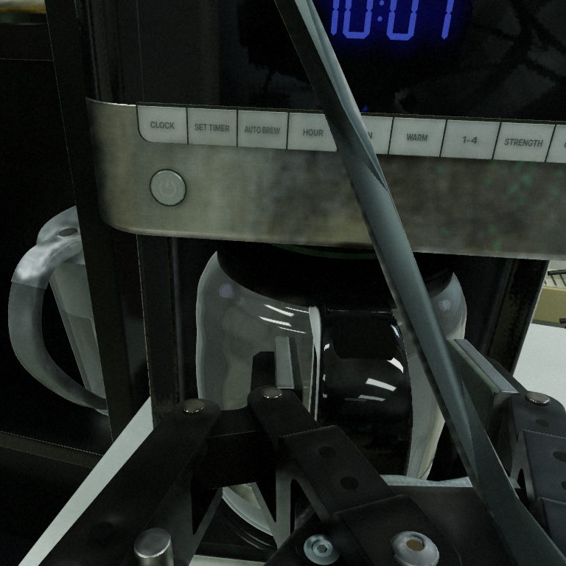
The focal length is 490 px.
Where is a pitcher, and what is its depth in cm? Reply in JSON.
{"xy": [21, 320], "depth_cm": 44.0}
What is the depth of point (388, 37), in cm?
14.3
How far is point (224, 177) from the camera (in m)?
0.166
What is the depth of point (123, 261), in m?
0.401
